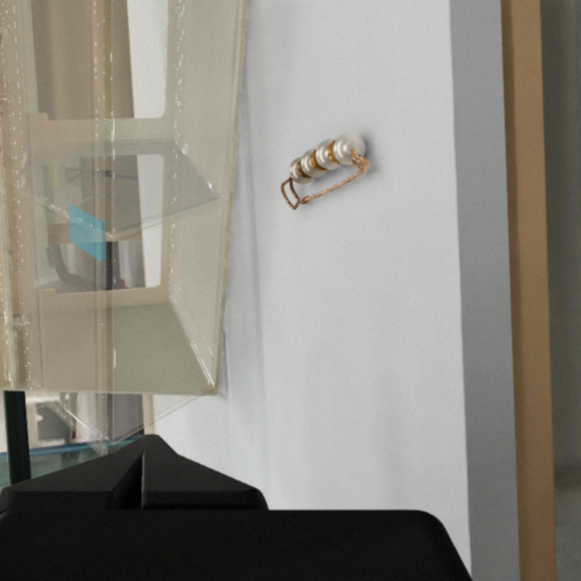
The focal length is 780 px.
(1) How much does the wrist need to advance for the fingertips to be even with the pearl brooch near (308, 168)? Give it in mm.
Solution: 124
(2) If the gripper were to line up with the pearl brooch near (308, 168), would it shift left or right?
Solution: right
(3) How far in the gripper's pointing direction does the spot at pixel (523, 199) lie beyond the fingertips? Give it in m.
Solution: 0.055
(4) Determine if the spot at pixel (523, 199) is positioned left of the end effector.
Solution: no
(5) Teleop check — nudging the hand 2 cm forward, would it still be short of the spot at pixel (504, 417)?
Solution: yes
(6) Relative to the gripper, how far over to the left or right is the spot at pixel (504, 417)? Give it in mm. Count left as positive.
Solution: -103
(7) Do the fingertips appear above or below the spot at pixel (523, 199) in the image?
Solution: below
